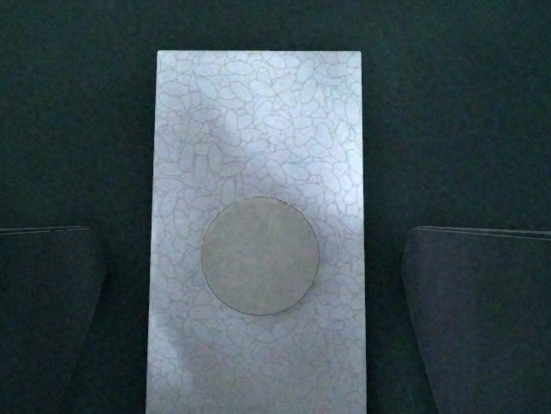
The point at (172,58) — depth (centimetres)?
9.5 cm.

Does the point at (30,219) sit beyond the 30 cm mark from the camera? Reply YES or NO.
NO.

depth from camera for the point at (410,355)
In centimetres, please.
11.2 cm.

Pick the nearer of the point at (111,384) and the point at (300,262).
The point at (300,262).

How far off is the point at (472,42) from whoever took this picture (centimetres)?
12.0 cm.

